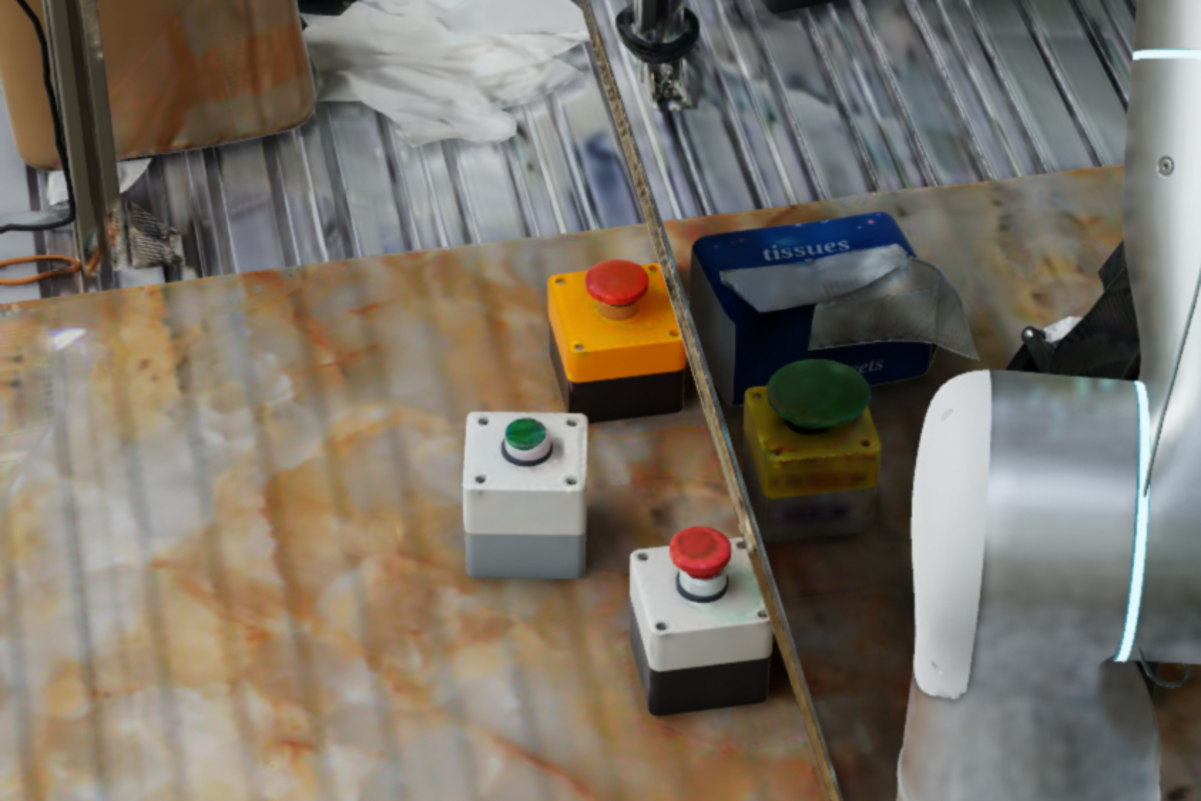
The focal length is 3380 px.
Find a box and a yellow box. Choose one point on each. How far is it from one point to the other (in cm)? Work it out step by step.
Box: at (516, 530), depth ≈ 198.7 cm
Yellow box: at (807, 416), depth ≈ 199.3 cm
Gap in the image plane ≈ 18.4 cm
Depth gap = 199.3 - 198.7 = 0.6 cm
Straight-line distance = sqrt(gap in the image plane^2 + depth gap^2) = sqrt(18.4^2 + 0.6^2) = 18.4 cm
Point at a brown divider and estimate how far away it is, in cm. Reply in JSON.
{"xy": [791, 664], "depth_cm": 168.6}
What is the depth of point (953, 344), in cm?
210.8
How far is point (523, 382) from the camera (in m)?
2.147
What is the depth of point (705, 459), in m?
2.099
